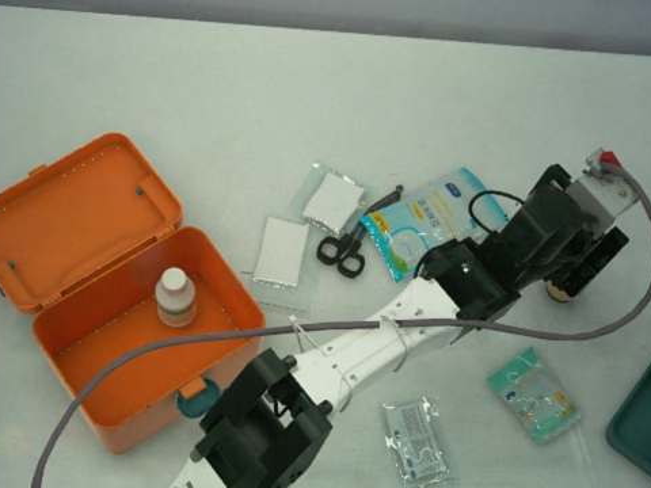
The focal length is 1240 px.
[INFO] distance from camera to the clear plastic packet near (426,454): 5 feet
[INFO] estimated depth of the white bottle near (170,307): 5 feet
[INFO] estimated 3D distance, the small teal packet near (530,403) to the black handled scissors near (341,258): 1 foot
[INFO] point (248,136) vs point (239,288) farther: Point (248,136)
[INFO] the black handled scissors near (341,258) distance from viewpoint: 5 feet
